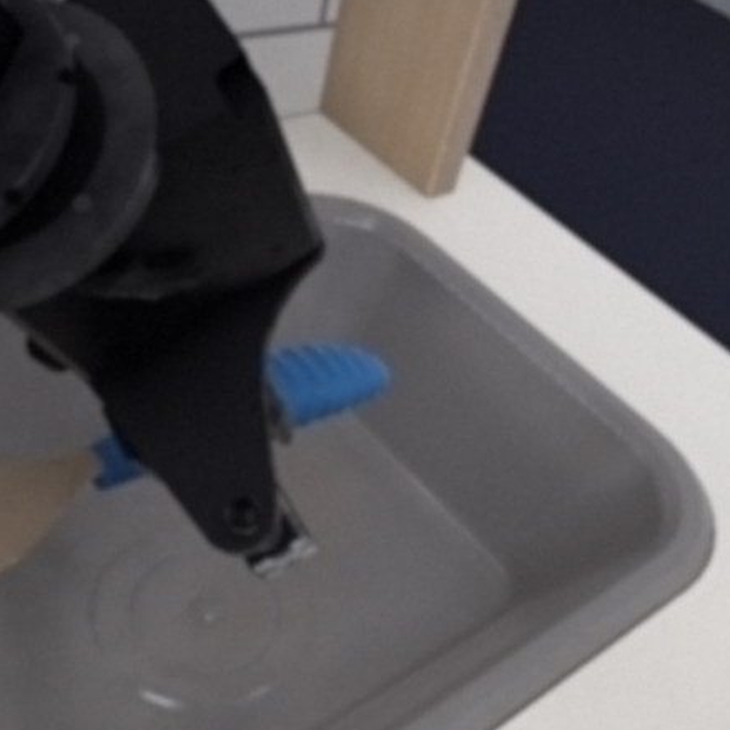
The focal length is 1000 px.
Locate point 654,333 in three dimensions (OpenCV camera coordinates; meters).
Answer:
(0.101, -0.011, 0.352)

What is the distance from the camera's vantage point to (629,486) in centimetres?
29.9

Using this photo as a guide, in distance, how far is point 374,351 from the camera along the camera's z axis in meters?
0.36

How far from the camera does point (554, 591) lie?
29.7cm

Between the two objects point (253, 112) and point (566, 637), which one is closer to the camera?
point (253, 112)

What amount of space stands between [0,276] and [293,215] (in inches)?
1.89

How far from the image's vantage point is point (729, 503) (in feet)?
0.96

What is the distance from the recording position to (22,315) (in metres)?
0.14

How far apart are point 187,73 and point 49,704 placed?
0.19m

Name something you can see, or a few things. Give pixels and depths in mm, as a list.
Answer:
- blue fork (7,524): 209 mm

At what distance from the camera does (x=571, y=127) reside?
1.71m

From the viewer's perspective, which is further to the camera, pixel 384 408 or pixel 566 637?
pixel 384 408

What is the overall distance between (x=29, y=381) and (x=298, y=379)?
0.11m

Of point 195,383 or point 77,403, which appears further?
point 77,403

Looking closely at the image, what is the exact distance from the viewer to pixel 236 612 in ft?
0.96

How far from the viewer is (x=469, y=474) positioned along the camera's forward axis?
1.101 feet

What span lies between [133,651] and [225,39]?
195 millimetres

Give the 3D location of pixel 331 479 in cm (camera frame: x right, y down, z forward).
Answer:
(-1.1, 4.0, 34.3)
